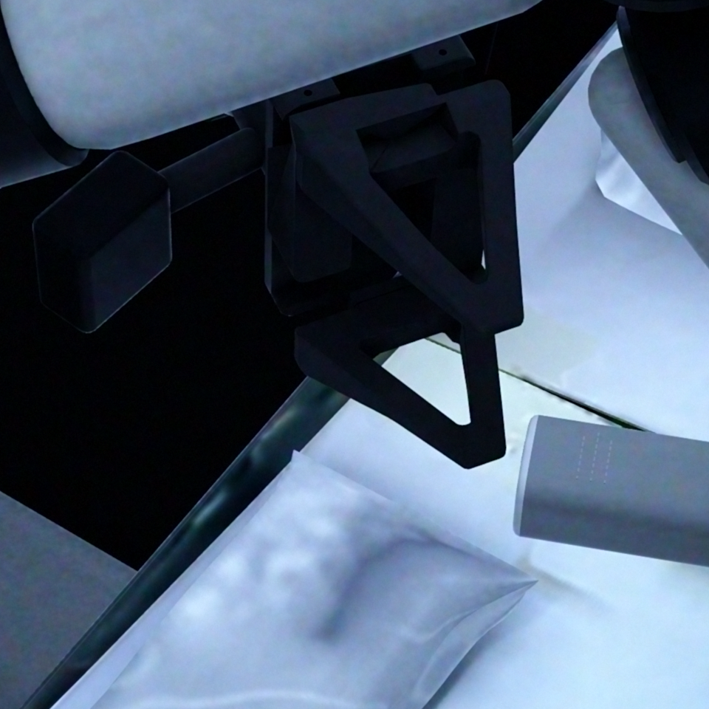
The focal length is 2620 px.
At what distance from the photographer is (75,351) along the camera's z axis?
2.064 metres

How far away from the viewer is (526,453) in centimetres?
75.7

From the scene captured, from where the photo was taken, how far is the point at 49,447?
200.7cm

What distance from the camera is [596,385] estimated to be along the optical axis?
3.506 feet

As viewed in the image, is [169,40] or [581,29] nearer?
[169,40]

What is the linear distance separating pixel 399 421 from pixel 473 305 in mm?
77

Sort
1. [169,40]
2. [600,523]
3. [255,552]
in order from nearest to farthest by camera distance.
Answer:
[169,40] < [600,523] < [255,552]

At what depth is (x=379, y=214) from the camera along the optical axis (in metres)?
0.770

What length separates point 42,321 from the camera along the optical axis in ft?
6.843

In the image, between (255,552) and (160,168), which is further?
(160,168)

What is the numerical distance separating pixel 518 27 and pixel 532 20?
0.015 m

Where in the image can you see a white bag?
(353, 642)

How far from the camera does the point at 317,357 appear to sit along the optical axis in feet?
2.767

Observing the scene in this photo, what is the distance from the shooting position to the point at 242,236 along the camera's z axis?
2.128 metres

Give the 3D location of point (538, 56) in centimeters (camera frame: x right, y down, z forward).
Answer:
(15.6, -25.4, 223.4)

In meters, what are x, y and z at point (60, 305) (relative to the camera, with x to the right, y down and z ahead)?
(-0.092, -0.015, 0.819)

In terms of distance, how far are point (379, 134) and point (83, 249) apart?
96 mm
